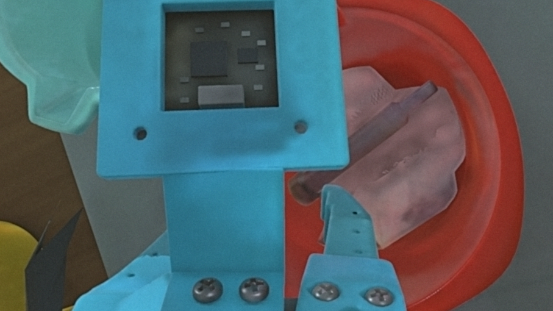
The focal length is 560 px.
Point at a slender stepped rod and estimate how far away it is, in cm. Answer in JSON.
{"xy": [300, 185], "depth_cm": 26.7}
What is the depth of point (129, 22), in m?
0.10
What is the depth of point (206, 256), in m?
0.10
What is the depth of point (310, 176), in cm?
26.6
